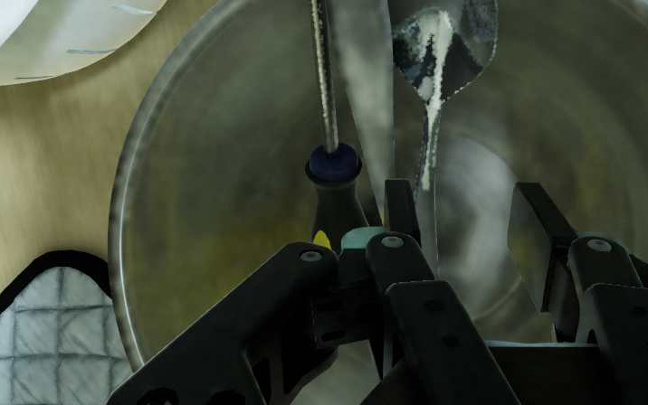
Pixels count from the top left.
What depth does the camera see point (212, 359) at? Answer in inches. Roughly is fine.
4 inches
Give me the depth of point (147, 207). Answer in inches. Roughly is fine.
9 inches
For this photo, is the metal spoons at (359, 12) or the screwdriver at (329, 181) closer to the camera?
The metal spoons
